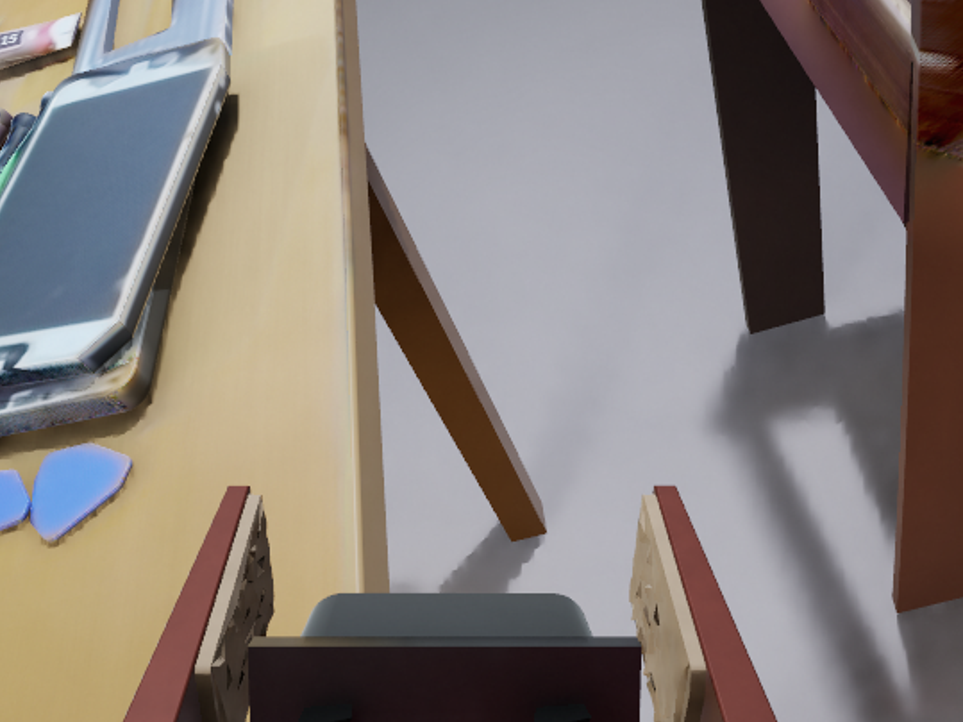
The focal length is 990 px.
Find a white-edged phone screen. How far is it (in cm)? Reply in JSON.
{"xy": [127, 179], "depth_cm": 35.0}
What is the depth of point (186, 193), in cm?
34.7
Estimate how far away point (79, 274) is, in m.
0.326
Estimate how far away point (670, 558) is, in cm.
14.4
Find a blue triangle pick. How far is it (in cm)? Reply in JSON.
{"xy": [54, 501], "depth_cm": 29.6}
